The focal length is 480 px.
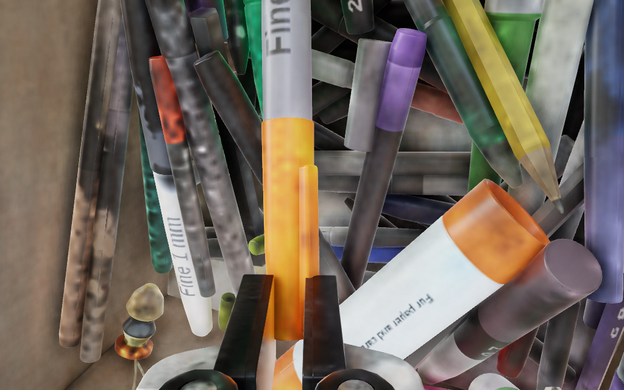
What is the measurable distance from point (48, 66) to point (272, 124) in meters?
0.07

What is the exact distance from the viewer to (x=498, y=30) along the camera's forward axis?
0.392 feet

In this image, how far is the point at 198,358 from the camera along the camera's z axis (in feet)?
0.27

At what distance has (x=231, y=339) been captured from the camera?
8.3 cm

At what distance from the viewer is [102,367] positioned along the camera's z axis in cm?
18.7

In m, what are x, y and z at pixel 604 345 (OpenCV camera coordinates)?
(0.096, 0.049, 0.157)

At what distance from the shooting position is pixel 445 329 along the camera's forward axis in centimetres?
14.8

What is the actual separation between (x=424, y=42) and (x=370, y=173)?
0.04 m

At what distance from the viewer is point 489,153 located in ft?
0.39

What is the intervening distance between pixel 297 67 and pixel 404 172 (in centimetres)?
6.6

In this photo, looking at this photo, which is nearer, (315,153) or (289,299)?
(289,299)

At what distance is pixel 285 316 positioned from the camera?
10.8 centimetres

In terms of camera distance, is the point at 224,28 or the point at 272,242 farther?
the point at 224,28

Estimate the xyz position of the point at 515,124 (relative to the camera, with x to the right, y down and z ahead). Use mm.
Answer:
(47, -16, 110)

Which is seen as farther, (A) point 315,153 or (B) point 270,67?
(A) point 315,153

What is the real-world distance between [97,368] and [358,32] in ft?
0.52

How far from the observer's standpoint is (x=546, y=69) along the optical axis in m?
0.12
